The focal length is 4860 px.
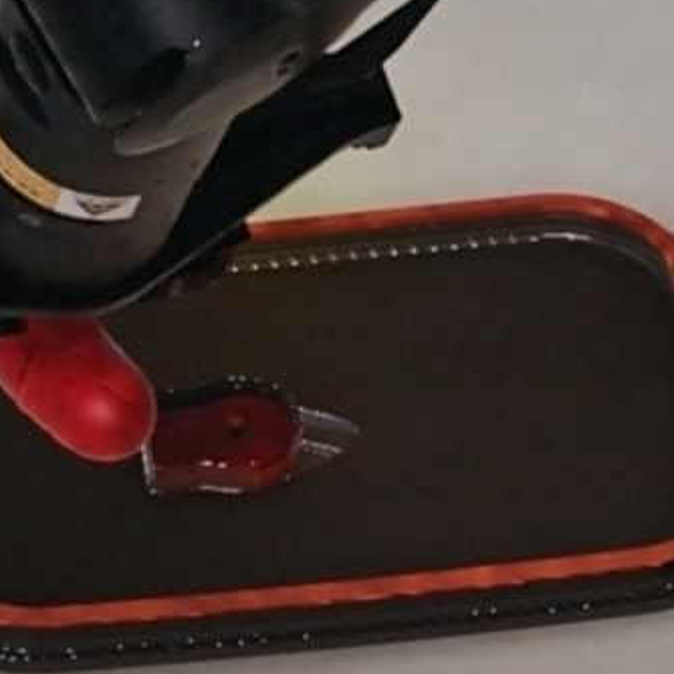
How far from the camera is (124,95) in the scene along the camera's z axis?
968 millimetres

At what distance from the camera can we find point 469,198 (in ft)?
4.329

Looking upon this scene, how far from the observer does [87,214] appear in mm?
1051

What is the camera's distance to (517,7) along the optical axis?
138.5 centimetres
